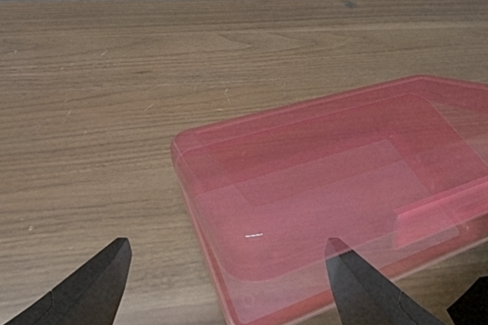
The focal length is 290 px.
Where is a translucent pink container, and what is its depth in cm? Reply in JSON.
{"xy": [314, 200], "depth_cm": 10.2}
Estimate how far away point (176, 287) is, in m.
0.195
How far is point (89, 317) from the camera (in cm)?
9.4
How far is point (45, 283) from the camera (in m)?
0.190
